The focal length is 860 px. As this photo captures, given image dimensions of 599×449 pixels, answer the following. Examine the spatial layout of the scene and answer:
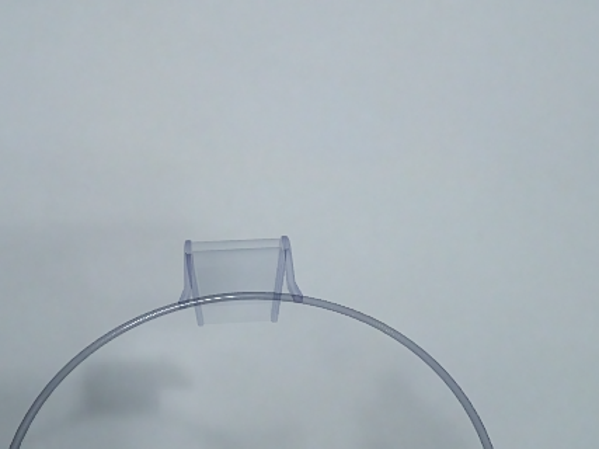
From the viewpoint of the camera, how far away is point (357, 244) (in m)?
0.254

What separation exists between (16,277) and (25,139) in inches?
2.29

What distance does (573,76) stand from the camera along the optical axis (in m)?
0.315

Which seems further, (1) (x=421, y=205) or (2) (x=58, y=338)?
(1) (x=421, y=205)

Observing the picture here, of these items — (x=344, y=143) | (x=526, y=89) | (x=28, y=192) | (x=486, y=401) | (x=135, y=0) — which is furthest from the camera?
(x=135, y=0)

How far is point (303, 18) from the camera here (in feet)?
1.091

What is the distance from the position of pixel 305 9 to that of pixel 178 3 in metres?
0.050

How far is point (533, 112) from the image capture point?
0.983 feet

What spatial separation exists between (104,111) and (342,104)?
0.082m

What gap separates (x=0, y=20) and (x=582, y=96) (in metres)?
0.217

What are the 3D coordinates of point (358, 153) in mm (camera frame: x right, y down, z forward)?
(19, -23, 281)

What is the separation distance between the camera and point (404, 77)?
1.017ft

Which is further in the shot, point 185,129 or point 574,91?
point 574,91

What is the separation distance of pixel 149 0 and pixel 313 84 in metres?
0.081

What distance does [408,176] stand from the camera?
275 mm

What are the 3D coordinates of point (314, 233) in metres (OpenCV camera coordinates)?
(0.005, 0.003, 0.257)

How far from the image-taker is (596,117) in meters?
0.300

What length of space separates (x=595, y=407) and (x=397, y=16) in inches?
6.97

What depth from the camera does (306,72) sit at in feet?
1.016

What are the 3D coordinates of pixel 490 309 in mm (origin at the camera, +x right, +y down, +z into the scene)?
(53, 24, 240)

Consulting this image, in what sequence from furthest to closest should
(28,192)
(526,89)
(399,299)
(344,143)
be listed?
(526,89) > (344,143) > (28,192) > (399,299)

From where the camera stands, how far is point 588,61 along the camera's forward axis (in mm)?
322

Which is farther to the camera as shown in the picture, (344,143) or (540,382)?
(344,143)
